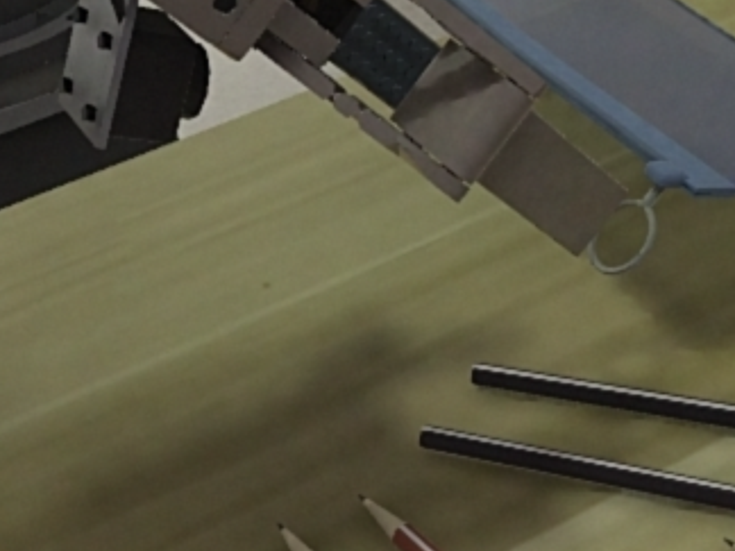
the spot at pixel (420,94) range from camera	354 millimeters
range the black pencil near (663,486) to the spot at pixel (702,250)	118 millimeters
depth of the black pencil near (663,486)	423 millimeters
